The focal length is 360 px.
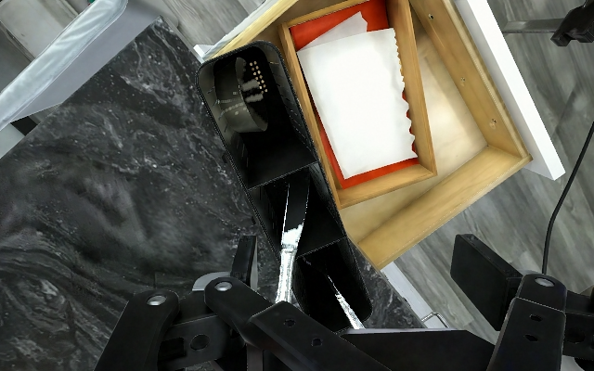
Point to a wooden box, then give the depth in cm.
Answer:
[396, 13], 45.5 cm

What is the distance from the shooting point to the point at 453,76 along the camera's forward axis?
0.524m

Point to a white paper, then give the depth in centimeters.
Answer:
(359, 107), 51.8 centimeters

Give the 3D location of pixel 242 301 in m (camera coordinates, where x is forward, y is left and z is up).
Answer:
(0.100, 0.015, -0.032)

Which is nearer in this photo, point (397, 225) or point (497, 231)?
point (397, 225)

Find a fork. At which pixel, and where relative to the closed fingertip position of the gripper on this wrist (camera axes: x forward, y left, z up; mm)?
[315, 260], offset (206, 6, -51)

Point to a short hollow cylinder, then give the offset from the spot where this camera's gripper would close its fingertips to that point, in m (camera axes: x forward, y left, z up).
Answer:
(235, 99), offset (0.108, 0.073, 0.093)

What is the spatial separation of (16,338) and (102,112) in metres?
0.292

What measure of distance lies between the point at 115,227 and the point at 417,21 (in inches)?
18.34

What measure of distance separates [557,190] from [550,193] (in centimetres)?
2.9

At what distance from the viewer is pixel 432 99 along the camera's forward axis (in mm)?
541

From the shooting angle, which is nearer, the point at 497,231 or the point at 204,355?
the point at 204,355

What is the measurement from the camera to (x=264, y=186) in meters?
0.363

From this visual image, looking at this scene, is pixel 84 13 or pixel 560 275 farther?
pixel 560 275

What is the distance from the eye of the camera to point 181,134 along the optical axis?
1.176 ft

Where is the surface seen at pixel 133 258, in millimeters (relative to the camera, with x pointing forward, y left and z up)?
(399, 182, -81)

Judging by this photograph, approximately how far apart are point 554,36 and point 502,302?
1.563ft

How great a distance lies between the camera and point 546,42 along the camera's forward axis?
1.268 meters

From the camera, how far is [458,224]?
1.496 metres

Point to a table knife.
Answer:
(301,191)

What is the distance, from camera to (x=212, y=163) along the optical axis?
0.374 m

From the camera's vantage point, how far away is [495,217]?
4.948 feet
